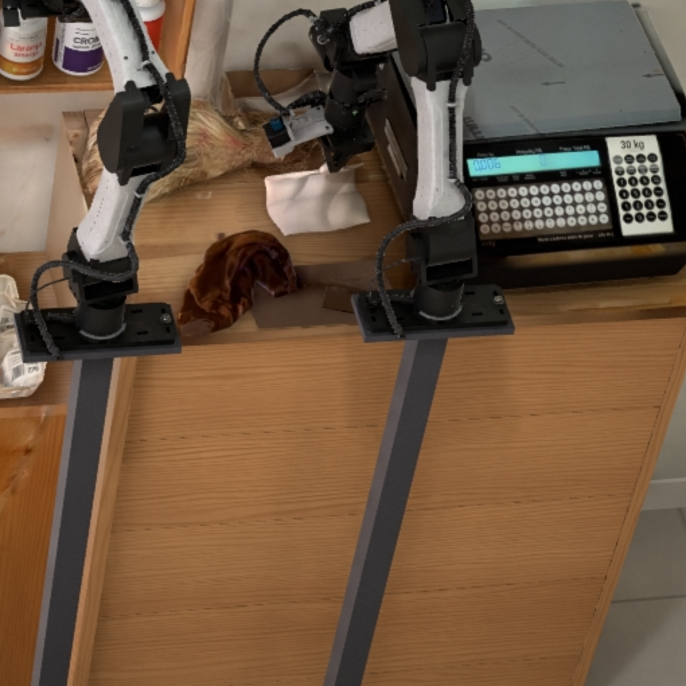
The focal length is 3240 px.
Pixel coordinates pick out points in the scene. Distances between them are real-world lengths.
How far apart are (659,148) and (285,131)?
0.535m

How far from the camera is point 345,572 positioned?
487.5 cm

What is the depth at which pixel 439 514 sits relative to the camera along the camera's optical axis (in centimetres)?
482.6

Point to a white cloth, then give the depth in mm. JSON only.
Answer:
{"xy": [296, 191], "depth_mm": 4626}

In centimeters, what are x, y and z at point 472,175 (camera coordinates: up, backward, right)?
(23.2, -449.0, 18.0)

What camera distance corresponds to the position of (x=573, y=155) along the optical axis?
4.538 m

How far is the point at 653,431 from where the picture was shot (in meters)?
4.797

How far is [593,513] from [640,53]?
2.365 feet

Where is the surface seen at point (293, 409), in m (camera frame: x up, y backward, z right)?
(-0.094, -4.581, -0.069)

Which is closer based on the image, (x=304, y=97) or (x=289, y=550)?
(x=304, y=97)

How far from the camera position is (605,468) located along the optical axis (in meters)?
4.838

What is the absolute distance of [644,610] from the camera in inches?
217.09

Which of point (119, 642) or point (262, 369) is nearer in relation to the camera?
point (262, 369)

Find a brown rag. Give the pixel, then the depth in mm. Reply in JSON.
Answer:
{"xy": [218, 288], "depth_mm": 4454}

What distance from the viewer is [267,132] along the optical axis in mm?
4497

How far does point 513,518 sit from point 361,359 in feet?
1.552

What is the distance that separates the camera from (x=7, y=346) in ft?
15.244

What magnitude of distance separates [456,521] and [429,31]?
95.9 cm

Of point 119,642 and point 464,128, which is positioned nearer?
point 464,128
